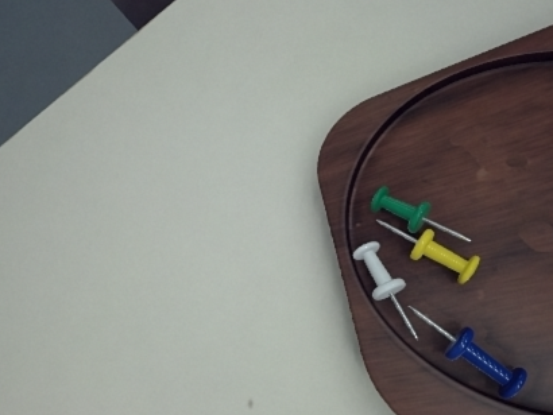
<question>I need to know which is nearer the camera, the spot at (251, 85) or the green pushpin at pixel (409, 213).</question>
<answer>the green pushpin at pixel (409, 213)</answer>
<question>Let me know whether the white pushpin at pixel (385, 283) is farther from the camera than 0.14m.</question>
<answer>nope</answer>
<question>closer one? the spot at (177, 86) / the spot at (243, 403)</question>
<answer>the spot at (243, 403)</answer>
